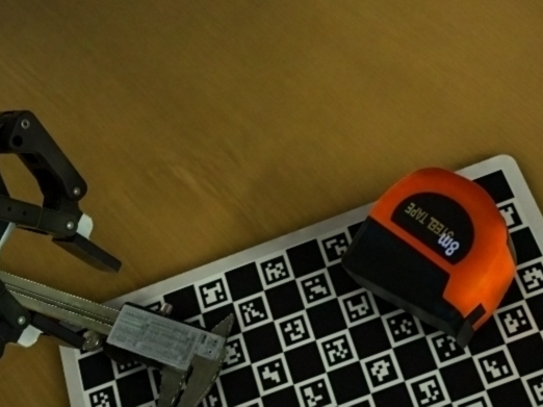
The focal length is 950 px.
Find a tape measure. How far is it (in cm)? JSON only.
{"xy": [420, 247], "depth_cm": 51.5}
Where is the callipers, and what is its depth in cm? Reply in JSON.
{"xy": [161, 344], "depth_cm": 54.8}
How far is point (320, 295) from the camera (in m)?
0.56
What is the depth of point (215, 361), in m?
0.54
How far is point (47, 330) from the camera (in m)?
0.51
